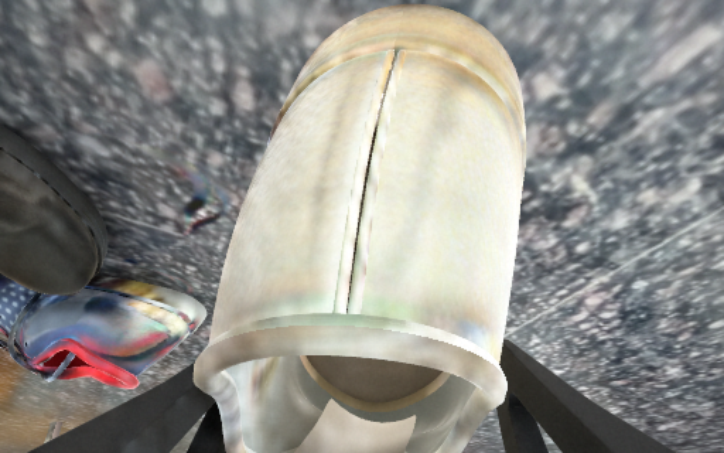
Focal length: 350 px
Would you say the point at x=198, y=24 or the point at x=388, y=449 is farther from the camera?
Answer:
point at x=198, y=24
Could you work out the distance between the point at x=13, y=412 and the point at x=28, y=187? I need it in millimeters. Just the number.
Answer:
790
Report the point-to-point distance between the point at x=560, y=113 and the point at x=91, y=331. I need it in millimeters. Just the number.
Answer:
382
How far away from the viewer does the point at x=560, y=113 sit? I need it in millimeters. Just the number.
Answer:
198
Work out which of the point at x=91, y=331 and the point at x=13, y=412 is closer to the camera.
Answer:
point at x=91, y=331
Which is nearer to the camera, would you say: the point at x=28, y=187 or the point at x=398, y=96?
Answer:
point at x=398, y=96
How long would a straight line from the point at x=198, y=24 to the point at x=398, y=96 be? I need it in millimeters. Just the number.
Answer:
157
